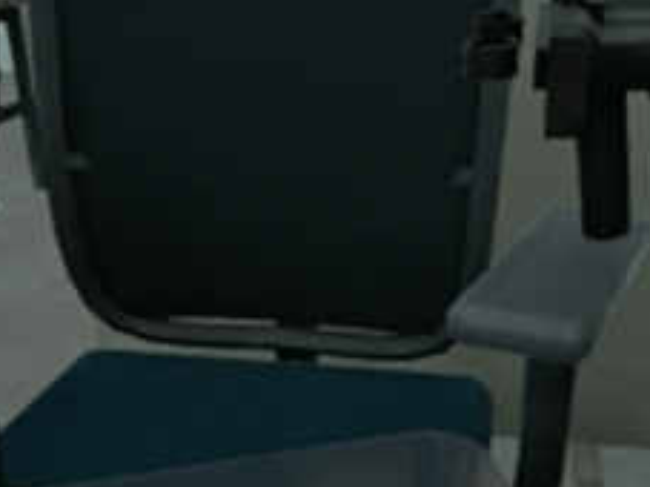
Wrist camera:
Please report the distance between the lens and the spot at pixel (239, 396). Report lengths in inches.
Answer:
Maybe 36.6 in.
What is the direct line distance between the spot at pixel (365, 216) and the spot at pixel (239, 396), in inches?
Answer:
About 9.1 in.
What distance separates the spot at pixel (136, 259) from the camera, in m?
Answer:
Estimated at 1.006 m.
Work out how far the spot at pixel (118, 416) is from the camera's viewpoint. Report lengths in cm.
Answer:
Looks like 89.5 cm.
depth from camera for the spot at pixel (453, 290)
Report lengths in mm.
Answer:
930 mm.
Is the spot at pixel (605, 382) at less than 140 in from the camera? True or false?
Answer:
True
